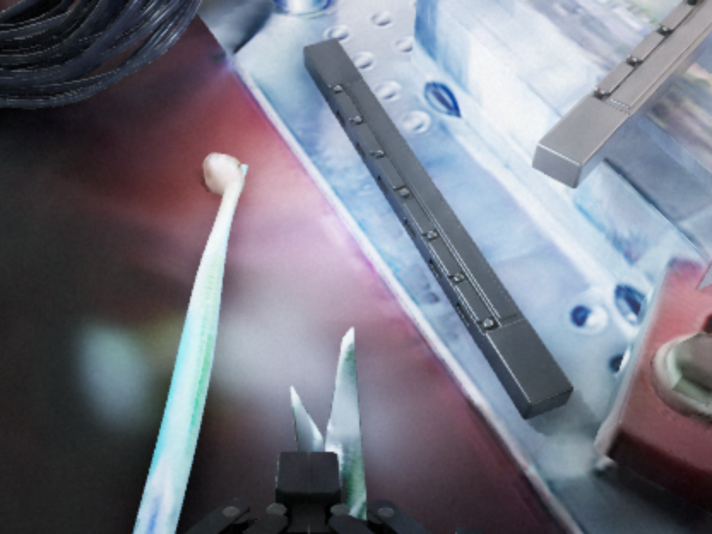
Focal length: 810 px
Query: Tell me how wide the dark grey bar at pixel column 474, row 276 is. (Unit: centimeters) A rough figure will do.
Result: 2 cm.
